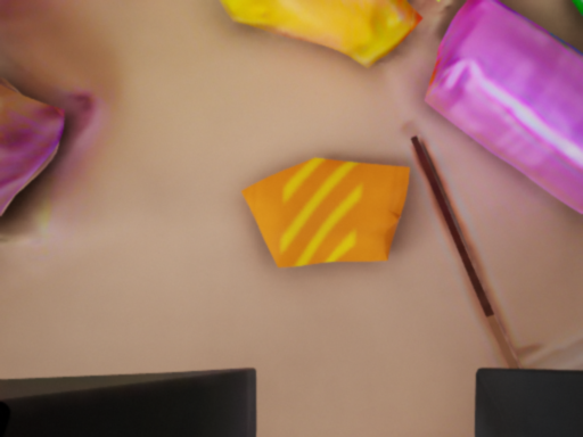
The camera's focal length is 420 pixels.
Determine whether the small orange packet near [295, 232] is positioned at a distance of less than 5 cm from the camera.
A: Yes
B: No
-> B
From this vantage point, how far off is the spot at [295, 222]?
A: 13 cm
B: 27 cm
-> A
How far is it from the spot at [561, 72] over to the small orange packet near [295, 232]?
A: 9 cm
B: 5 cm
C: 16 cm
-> A
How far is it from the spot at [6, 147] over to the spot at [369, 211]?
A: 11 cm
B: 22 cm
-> A
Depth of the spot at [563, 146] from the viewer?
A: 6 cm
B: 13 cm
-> B
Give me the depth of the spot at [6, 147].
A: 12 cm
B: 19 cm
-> A
